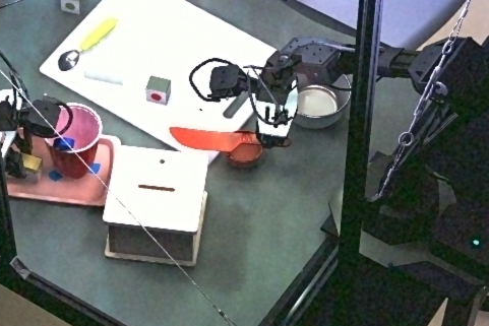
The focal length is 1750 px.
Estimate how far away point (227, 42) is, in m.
3.09
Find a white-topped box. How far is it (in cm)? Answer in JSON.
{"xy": [166, 176], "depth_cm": 281.3}
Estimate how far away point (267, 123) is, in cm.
275.6
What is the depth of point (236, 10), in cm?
314.0
